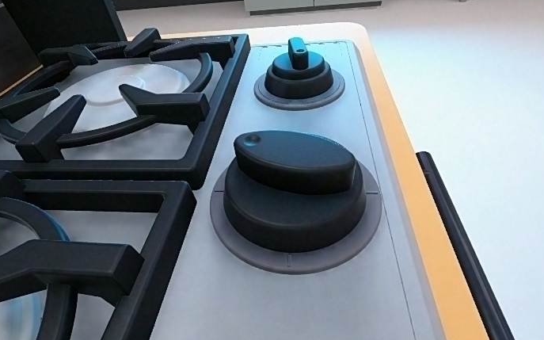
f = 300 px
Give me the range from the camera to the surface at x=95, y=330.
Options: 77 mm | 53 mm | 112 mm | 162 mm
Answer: 77 mm
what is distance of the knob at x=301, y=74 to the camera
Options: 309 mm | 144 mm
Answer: 144 mm
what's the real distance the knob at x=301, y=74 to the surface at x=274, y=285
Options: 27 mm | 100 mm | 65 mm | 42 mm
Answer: 100 mm
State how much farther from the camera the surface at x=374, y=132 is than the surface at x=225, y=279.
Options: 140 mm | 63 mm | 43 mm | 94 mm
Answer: 43 mm
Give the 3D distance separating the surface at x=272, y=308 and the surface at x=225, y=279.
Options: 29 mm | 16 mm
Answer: 16 mm
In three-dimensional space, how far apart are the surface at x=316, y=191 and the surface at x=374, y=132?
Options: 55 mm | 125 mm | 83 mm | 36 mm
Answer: 55 mm
